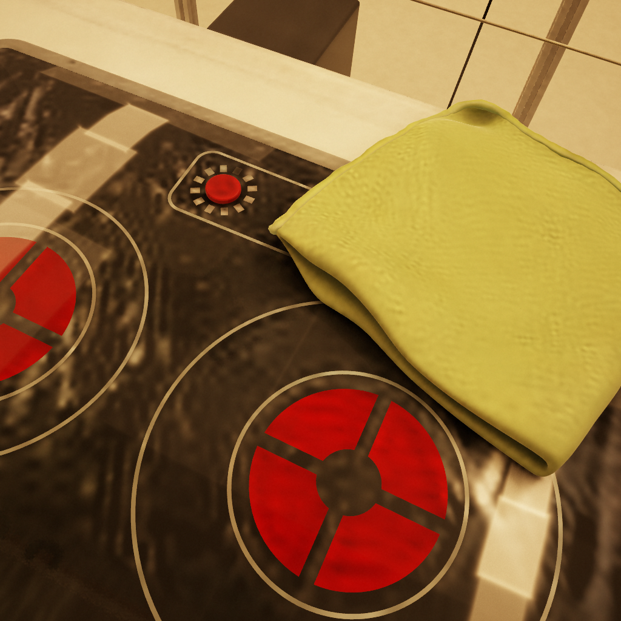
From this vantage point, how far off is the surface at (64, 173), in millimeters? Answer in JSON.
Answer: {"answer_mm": 193}
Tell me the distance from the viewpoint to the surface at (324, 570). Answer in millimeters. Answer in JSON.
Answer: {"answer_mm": 135}
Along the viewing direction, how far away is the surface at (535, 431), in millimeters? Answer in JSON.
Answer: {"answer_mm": 139}
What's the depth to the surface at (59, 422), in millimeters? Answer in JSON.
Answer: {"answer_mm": 150}
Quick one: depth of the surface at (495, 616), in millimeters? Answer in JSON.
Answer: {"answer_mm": 132}
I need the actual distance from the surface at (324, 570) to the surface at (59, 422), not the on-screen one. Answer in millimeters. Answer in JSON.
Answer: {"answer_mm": 77}
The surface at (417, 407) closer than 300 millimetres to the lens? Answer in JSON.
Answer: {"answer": true}
